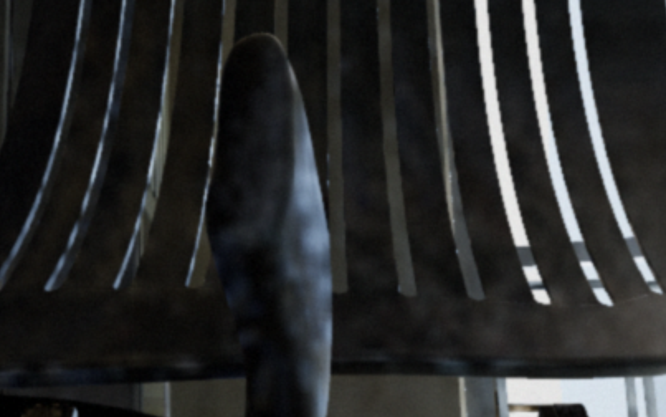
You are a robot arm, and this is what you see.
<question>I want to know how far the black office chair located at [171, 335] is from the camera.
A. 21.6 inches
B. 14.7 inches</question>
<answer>B</answer>
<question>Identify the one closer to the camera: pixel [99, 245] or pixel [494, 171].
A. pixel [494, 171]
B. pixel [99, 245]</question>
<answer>B</answer>
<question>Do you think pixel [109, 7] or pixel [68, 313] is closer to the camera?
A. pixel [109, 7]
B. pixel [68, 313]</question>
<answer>B</answer>
